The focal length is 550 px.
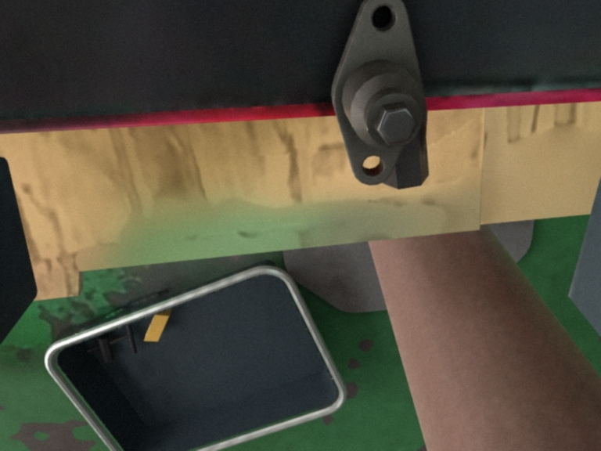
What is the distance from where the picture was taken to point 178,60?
130 mm

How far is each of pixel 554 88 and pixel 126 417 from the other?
124.1 centimetres

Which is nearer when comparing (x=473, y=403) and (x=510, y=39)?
(x=510, y=39)

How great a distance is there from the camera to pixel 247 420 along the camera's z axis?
117.5 centimetres

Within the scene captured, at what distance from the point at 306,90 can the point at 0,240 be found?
82mm

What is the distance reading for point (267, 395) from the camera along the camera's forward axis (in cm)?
120.4

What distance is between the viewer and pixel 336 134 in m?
0.290

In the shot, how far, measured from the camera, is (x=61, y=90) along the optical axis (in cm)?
13.2

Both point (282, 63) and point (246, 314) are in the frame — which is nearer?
point (282, 63)

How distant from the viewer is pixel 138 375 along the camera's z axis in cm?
119.2

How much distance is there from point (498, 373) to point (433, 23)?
412 millimetres

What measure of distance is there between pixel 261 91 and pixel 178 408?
3.988 feet

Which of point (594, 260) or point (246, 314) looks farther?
point (246, 314)

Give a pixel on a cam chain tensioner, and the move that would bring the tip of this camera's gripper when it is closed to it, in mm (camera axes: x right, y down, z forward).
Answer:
[377, 84], offset (15, -29, 34)

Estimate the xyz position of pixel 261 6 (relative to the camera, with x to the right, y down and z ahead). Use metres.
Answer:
(-0.009, -0.049, 0.125)

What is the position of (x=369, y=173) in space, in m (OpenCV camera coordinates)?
(0.017, -0.013, 0.138)

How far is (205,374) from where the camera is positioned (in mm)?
1195

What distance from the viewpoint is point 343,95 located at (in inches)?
4.93
